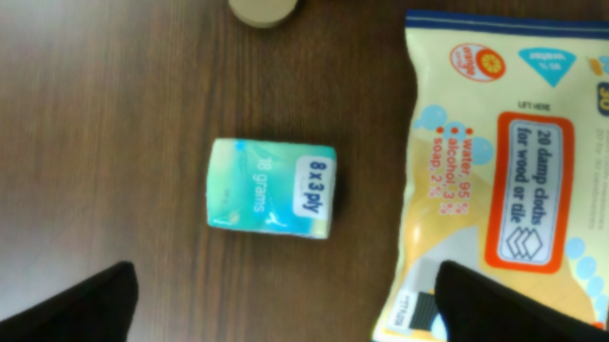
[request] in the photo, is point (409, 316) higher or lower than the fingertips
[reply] Lower.
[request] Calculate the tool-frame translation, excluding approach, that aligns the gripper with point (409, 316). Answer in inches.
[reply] Right 2.8 in and down 3.0 in.
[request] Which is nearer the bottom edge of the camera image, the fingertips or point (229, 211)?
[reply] The fingertips.
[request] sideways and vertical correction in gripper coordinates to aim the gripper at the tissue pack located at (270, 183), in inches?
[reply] Left 0.3 in and down 0.4 in.
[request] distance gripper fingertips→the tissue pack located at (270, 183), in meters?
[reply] 0.088 m.
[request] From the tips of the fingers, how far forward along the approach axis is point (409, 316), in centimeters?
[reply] 5.4 cm.
